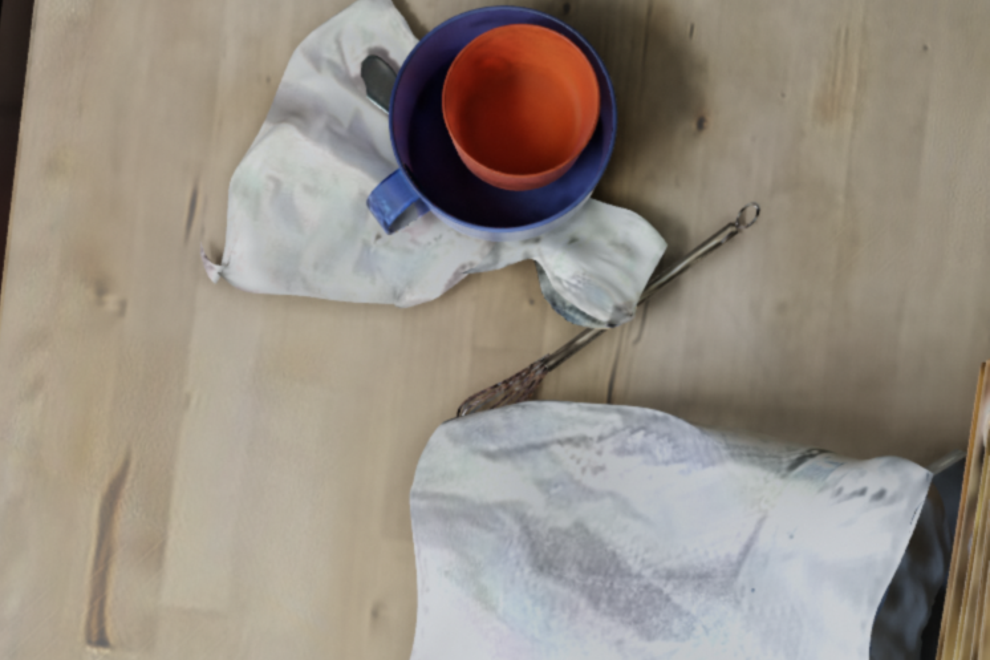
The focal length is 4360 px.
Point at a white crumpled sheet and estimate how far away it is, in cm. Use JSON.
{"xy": [656, 650], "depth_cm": 195.0}
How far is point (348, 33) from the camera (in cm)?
208.6
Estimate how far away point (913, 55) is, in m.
2.066
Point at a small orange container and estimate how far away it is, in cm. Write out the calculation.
Location: (516, 113)
Edge pixels: (463, 162), (578, 46)
Size in pixels = sqrt((578 - 463)^2 + (162 - 46)^2) = 163 px
Physical size: about 7.6 cm
Depth = focal length * physical size / size in pixels = 4360 * 7.6 / 163 = 203.3 cm
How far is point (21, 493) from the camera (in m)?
2.092
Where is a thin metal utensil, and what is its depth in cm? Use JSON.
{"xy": [572, 345], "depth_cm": 206.7}
